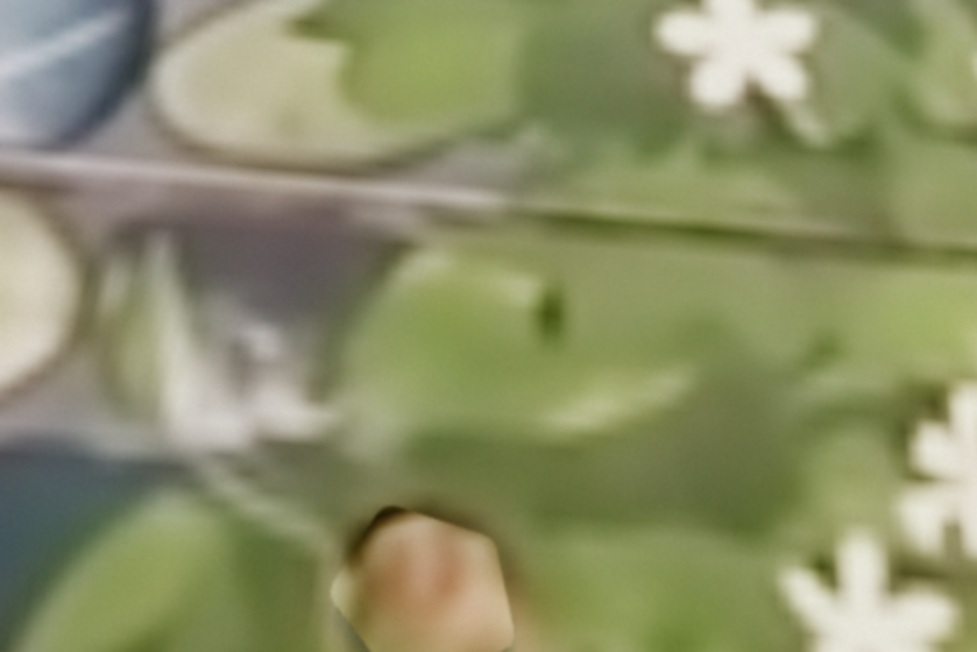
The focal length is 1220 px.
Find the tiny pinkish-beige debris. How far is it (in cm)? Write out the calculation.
Pixel: (430, 609)
Opposite edges: (343, 617), (498, 558)
Size in the image = √((498 − 343)² + (617 − 558)²) = 166 px
True size ≈ 1.9 cm
Distance = focal length × true size ÷ size in the image = 1220 × 1.9 ÷ 166 = 14.0 cm
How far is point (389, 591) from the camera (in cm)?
14.0
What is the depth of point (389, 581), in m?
0.141
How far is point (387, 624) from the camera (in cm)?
13.9
